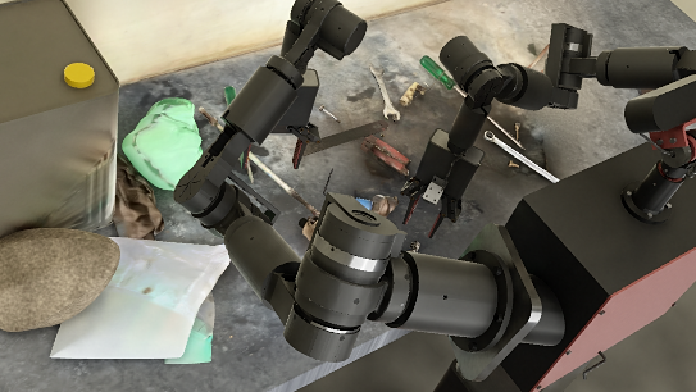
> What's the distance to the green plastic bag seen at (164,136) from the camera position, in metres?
1.56 m
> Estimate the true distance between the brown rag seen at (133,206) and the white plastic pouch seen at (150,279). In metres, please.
0.17 m
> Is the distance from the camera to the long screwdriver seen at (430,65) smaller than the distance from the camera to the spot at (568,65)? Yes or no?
no
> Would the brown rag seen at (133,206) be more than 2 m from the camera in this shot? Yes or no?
no
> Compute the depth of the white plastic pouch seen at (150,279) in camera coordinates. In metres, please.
1.47 m
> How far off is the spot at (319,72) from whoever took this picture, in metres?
1.95 m
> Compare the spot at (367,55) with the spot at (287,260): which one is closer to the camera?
the spot at (287,260)
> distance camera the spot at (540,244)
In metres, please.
1.08 m
